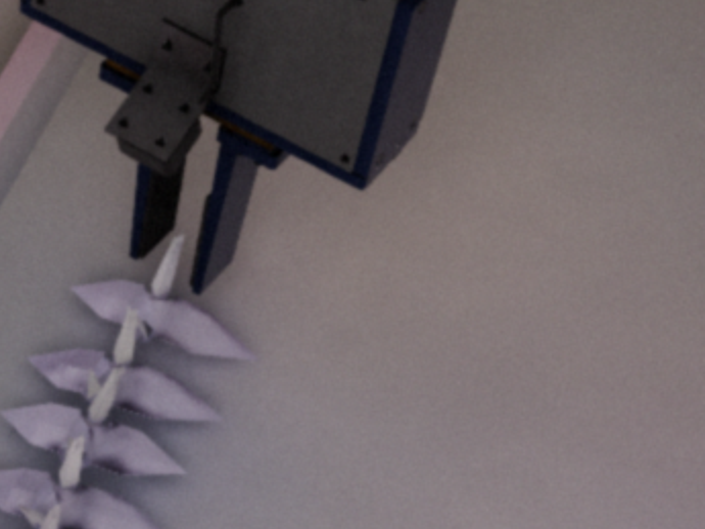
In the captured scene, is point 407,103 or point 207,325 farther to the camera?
point 207,325

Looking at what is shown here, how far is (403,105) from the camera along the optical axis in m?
0.670

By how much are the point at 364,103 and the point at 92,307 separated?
0.188 m

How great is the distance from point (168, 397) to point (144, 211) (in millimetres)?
77

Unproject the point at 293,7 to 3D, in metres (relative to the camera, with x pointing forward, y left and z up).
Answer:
(0.646, 0.020, 0.088)

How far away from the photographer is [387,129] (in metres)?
0.667

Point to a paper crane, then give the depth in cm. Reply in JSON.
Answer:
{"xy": [189, 321], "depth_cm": 78.7}

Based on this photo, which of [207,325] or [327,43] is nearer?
[327,43]

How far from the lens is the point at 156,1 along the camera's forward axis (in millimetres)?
676

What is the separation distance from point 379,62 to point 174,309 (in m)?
0.190

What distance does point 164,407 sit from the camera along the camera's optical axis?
762mm

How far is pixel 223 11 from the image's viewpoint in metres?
0.649

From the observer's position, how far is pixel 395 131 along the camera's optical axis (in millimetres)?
678

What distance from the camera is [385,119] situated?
65.7 centimetres

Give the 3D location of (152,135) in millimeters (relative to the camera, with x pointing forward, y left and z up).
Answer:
(675, 72, 46)

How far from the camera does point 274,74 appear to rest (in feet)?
2.190

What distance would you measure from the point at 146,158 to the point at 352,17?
99 millimetres
